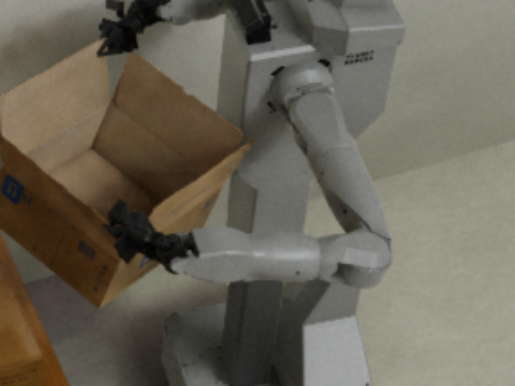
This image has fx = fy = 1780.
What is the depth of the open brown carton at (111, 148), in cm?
446.6
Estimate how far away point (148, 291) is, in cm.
579.5
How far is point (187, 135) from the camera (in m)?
4.441
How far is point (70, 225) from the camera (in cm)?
417.4
